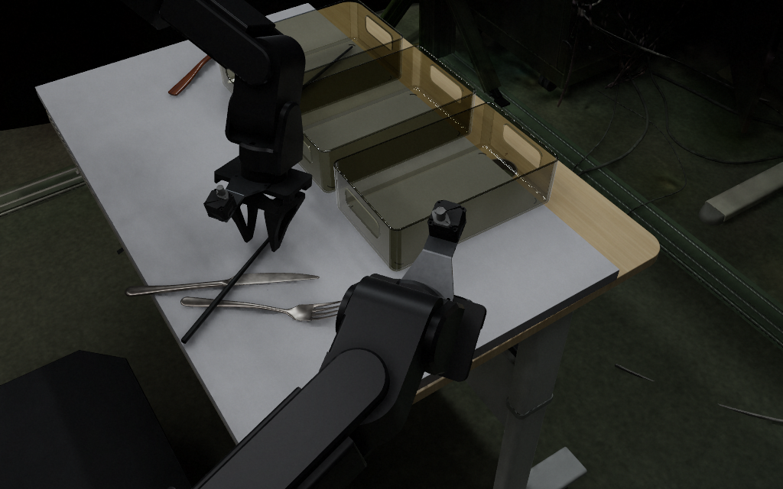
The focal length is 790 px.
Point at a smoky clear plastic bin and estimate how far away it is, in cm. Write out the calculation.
Position in the image: (403, 181)
Endpoints: (351, 223), (536, 137)
Apparent span = √((536 - 351)² + (223 - 137)²) = 204 px
Real span ≈ 27.5 cm
Depth = focal length · real span / apparent span = 790 · 27.5 / 204 = 106.5 cm
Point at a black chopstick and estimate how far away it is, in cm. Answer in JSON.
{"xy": [191, 330], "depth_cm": 90.7}
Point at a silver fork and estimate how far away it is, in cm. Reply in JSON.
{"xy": [307, 312], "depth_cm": 93.7}
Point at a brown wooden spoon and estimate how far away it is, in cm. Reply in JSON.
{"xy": [177, 89], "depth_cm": 125.5}
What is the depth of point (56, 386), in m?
1.321
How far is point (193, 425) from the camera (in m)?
1.559
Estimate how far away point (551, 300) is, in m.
0.956
